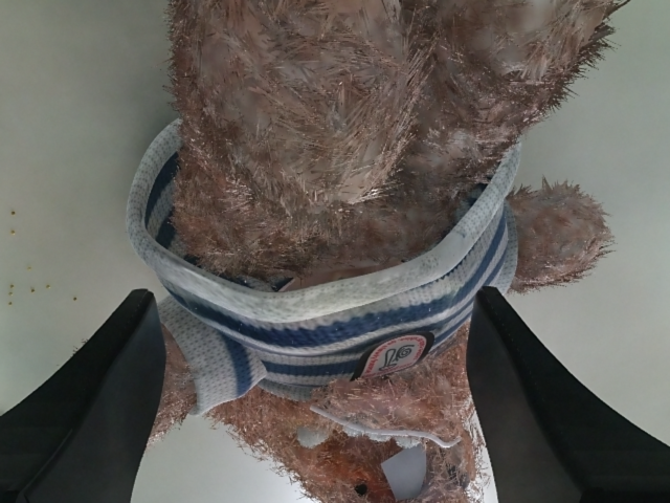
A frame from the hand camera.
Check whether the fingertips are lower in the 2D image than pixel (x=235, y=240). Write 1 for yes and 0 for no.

1

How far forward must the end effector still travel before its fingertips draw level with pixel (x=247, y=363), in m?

0.057 metres

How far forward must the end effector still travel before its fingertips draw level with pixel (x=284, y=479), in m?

0.186 metres

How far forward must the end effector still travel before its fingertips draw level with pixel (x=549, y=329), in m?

0.195 metres

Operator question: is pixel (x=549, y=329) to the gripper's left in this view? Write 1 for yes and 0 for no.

0

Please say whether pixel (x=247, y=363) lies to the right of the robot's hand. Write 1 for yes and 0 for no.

0

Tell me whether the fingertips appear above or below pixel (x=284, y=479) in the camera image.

above

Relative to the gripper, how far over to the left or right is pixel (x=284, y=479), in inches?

1.2 inches to the left

